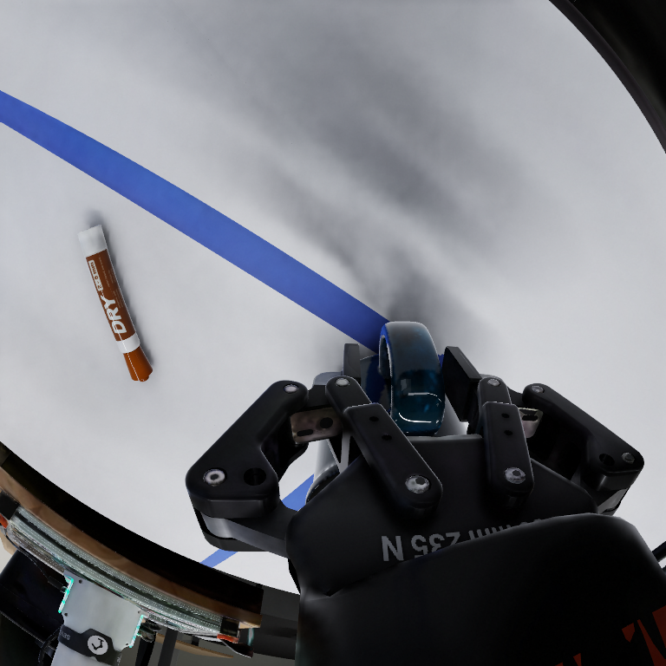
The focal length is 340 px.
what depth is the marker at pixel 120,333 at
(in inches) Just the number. 8.0
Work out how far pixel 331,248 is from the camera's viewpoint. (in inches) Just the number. 7.4
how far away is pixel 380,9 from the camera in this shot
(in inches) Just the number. 4.7
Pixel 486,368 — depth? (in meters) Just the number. 0.225
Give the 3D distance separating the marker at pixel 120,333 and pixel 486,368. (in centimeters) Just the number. 26.3
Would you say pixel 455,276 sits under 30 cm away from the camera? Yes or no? Yes.
